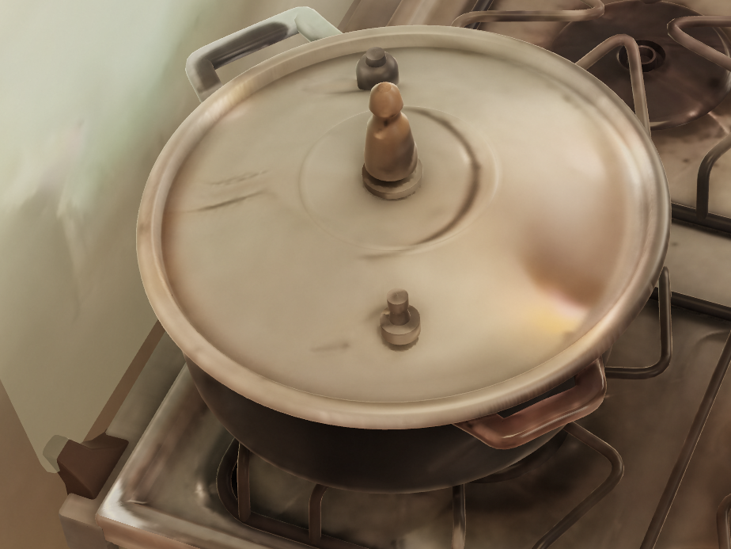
Operator: Depth estimate for the dark burner grate at (x=229, y=500), please. Answer in centimeters. Return JSON.
Robot: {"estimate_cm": 111.5}
Operator: Using depth, how far is the silver pressure cooker lid at (x=269, y=304) from the dark burner grate at (x=229, y=500) (centimeters)? Return JSON.
Robot: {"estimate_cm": 14.2}
Operator: Give me the range from the camera to the brown lid knob at (x=395, y=154). Answer in centimeters. Return JSON.
Robot: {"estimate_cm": 100.8}
Operator: Can you estimate how far pixel (x=606, y=219) is from the brown lid knob at (x=395, y=154) (centimeters)? Return JSON.
Robot: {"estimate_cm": 10.5}
Operator: What's the range from the camera to the silver pressure cooker lid at (x=269, y=304) (centimeters)? Return JSON.
Robot: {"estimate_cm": 101.4}
Operator: I'm trying to tell which is farther from the camera, pixel (x=517, y=547) or pixel (x=566, y=19). Return JSON.
Robot: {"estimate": "pixel (x=566, y=19)"}
Operator: Pixel (x=149, y=208) is it farther from camera than pixel (x=563, y=40)? Return JSON.
Robot: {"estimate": false}
Operator: Please tell me the depth of pixel (x=558, y=69) as seen from the camera. Answer in centimeters. Return JSON.
Robot: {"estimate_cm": 110.2}
